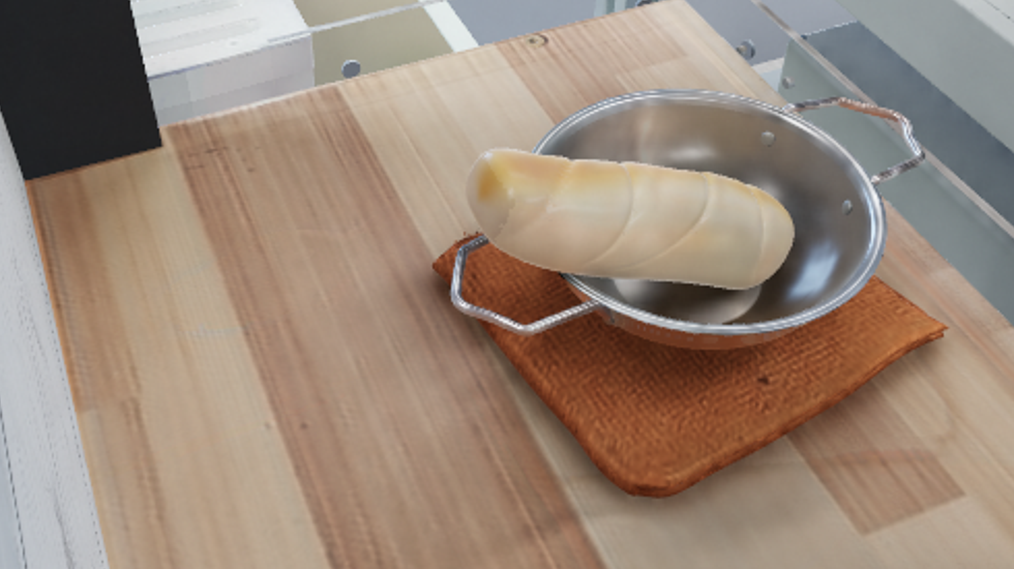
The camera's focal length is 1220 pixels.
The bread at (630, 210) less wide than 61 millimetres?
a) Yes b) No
a
